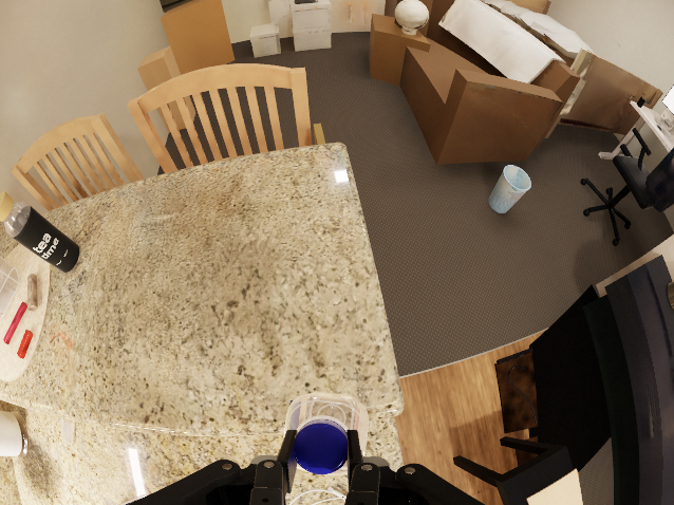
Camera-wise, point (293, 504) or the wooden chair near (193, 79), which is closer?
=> Point (293, 504), it seems.
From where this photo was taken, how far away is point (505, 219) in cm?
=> I'd estimate 161.4 cm.
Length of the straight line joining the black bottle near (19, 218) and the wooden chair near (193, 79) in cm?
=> Somewhere around 51.9 cm.
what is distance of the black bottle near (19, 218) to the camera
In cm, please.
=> Maybe 29.4 cm.
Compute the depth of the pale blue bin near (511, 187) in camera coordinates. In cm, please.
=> Around 140.4 cm.
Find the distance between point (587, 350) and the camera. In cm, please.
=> Somewhere near 122.4 cm.
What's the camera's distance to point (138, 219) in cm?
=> Approximately 50.1 cm.
